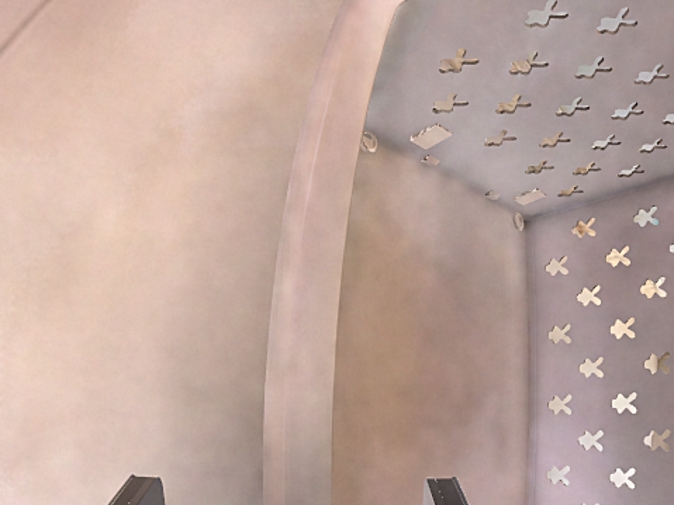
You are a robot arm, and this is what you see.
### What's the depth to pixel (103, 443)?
7.4 in

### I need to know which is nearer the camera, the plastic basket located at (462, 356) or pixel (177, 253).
pixel (177, 253)

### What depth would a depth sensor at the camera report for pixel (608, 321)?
13.6 in

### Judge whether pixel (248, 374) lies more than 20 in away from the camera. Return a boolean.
false

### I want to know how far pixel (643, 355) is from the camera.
12.6 in

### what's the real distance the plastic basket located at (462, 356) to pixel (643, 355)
5.1 in

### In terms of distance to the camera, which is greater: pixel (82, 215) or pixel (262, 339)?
pixel (262, 339)

